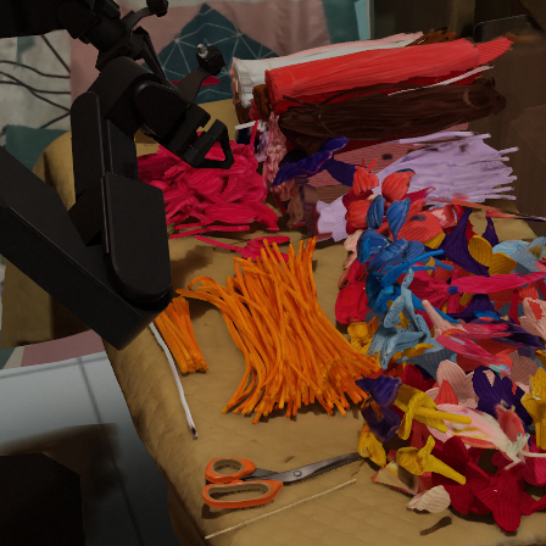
From the viewpoint of this photo, the orange handled scissors at <265, 478> is 8 feet away.
From the viewpoint of this photo, the yellow flower at <416, 464> is 8 feet away.
From the viewpoint of this photo, pixel <428, 362> is 8 feet away.
From the viewpoint of this photo, pixel <7, 209> is 7 feet away.
From the viewpoint of this photo, pixel <411, 358> is 8 feet away.
From the viewpoint of this photo, pixel <516, 272> is 9 feet away.
